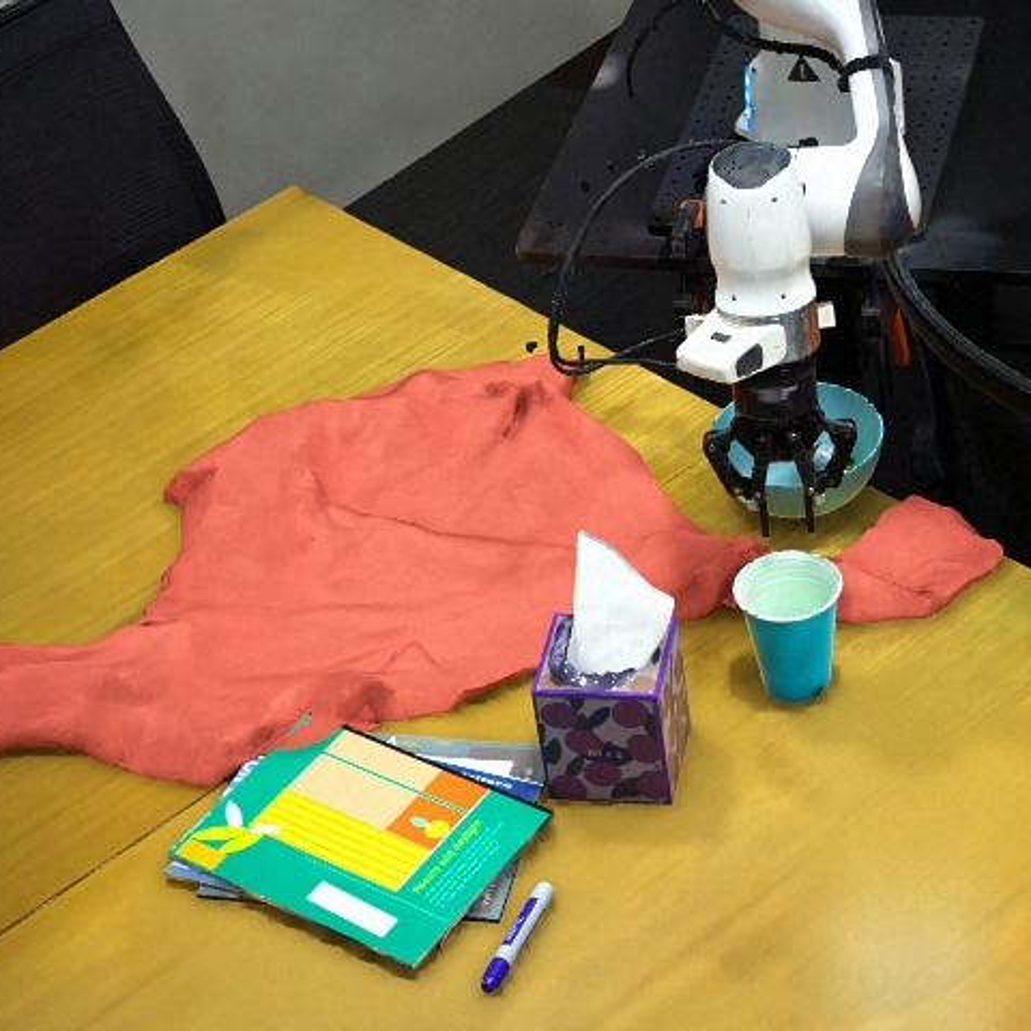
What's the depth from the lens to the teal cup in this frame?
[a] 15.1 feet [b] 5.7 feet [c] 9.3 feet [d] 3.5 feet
c
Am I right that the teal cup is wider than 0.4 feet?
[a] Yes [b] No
b
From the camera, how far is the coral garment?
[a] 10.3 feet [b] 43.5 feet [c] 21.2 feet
a
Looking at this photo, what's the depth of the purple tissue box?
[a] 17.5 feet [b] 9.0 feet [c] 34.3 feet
b
